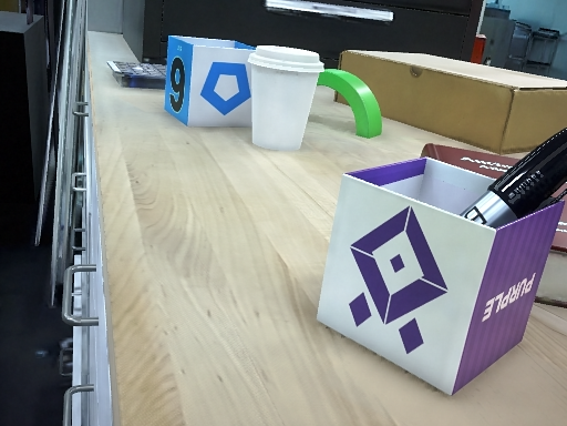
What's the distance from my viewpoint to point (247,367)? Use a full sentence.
The camera is separated from point (247,367) by 27.8cm.

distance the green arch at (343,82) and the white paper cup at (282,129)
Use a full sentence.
The distance of the green arch at (343,82) from the white paper cup at (282,129) is about 16.5cm.

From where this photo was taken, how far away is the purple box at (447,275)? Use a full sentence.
From the look of it, the purple box at (447,275) is 26.5cm from the camera.

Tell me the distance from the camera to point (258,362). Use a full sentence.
Looking through the camera, point (258,362) is about 28.3cm away.

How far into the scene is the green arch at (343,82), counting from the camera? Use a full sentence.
Looking through the camera, the green arch at (343,82) is about 77.2cm away.

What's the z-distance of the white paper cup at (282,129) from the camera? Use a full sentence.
The estimated depth of the white paper cup at (282,129) from the camera is 64.7cm.

